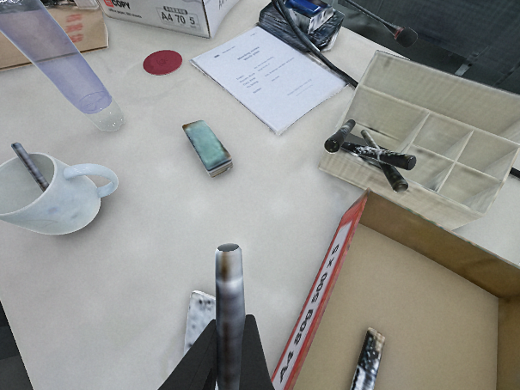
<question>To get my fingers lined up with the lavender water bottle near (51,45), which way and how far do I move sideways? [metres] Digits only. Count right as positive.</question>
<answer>-0.256</answer>
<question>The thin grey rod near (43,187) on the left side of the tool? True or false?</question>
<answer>true</answer>
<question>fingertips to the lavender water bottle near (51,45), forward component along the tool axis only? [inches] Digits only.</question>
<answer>9.3</answer>
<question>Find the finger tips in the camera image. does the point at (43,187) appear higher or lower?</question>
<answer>higher</answer>
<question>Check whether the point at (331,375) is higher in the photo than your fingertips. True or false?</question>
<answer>false</answer>
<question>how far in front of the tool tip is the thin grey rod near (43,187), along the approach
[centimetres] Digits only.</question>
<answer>20.1</answer>
